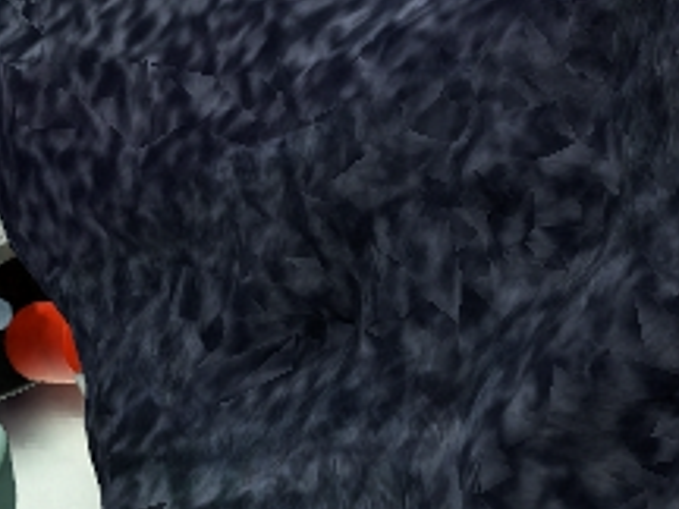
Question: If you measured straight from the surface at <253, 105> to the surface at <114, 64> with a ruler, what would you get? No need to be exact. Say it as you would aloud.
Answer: six centimetres

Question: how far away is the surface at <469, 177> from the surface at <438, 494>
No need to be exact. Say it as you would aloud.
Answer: seven centimetres

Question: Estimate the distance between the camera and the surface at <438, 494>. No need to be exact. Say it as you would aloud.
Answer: thirty-four centimetres

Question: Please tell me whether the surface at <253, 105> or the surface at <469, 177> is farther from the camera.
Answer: the surface at <253, 105>

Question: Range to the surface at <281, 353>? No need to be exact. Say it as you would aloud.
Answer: forty-one centimetres

